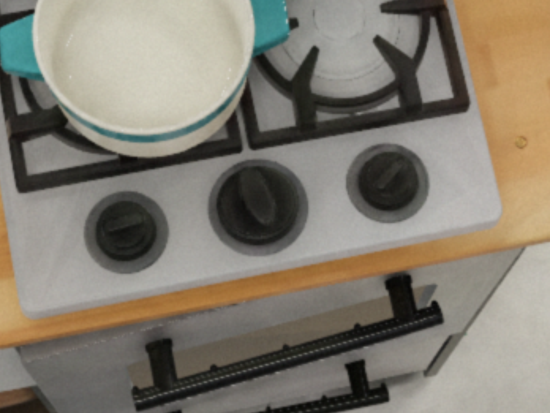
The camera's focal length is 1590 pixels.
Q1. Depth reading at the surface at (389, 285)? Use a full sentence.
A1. In this image, the depth of the surface at (389, 285) is roughly 101 cm.

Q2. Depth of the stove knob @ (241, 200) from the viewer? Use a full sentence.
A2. Along the camera's viewing axis, the stove knob @ (241, 200) is 93 cm out.

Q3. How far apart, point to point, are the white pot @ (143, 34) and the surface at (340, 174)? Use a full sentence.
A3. The direct distance between the white pot @ (143, 34) and the surface at (340, 174) works out to 14 cm.

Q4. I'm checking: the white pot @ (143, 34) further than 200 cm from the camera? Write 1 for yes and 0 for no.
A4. 0

